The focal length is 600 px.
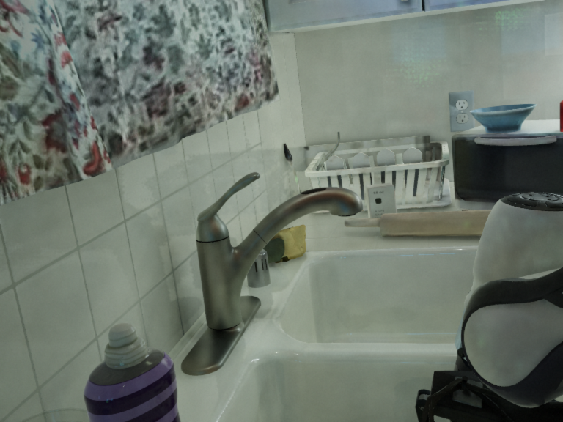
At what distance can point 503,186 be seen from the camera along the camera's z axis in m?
1.327

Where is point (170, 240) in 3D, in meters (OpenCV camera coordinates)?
(-0.168, 0.045, 0.910)

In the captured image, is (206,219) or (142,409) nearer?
(142,409)

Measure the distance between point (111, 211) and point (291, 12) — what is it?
0.913 m

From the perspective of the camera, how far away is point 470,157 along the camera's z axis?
135.8cm

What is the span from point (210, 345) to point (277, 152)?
74.5 centimetres

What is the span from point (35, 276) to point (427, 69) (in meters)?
1.400

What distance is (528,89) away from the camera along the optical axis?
1691 millimetres

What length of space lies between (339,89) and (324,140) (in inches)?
6.33

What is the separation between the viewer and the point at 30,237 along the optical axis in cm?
60.2

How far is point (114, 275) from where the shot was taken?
0.752 meters

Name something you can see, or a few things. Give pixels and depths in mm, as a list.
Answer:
- blue bowl (505, 116): 1285 mm
- faucet (214, 228): 891 mm
- rolling pin (427, 223): 1294 mm

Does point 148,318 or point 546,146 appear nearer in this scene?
point 148,318

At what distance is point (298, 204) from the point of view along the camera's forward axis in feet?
3.044

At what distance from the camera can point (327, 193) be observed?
939mm

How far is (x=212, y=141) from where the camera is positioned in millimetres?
1100

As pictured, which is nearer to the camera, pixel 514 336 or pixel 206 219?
pixel 514 336

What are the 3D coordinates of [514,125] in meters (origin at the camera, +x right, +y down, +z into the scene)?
(0.506, -0.186, 1.310)
